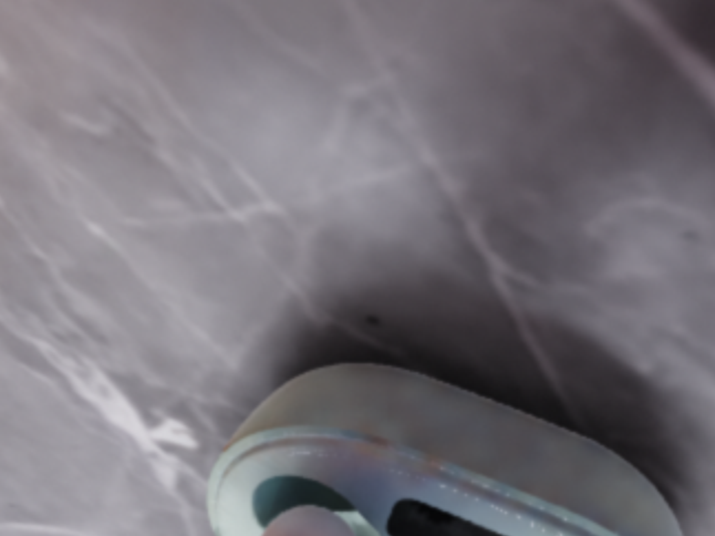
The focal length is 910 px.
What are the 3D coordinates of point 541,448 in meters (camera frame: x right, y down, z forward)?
(0.020, 0.020, 0.103)

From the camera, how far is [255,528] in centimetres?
11.3

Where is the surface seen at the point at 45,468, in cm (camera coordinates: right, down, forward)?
(-5.4, 3.5, 15.5)

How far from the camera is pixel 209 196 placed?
110mm

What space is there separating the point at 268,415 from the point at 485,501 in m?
0.027

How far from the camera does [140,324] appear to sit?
0.127 metres

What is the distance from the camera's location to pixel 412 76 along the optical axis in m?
0.093

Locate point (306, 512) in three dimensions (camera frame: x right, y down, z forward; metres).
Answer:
(-0.006, 0.027, 0.100)

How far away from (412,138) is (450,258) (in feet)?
0.050

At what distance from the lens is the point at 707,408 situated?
0.347 ft

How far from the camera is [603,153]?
0.092 metres

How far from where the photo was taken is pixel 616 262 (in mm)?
98

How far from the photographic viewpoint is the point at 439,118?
9.5 centimetres

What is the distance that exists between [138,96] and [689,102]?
59 mm

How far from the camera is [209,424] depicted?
0.135 metres
